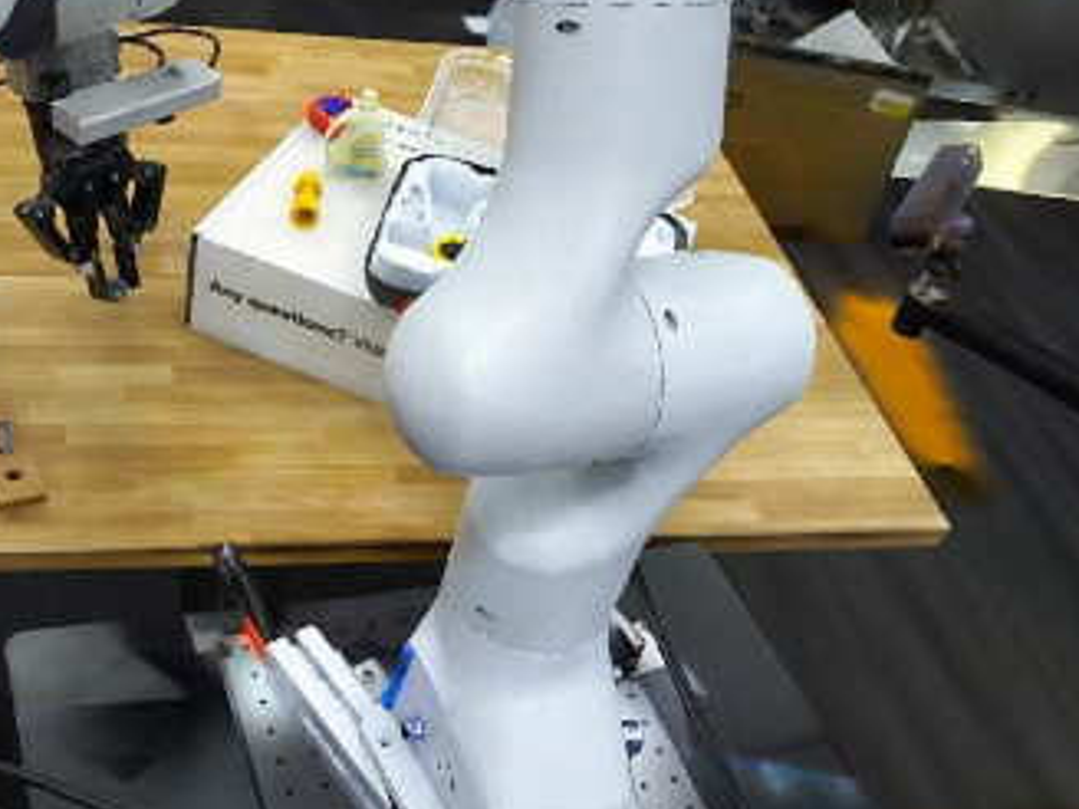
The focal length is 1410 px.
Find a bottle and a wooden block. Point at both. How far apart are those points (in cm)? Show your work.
Bottle: at (363, 152), depth ≈ 138.6 cm
Wooden block: at (14, 462), depth ≈ 116.3 cm
Offset across the image ≈ 40.1 cm
Depth offset = 138.6 - 116.3 = 22.3 cm
Total distance = √(offset across the image² + depth offset²) = √(40.1² + 22.3²) = 45.9 cm
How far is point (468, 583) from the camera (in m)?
0.857
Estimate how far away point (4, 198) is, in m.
1.471
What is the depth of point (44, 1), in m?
0.917
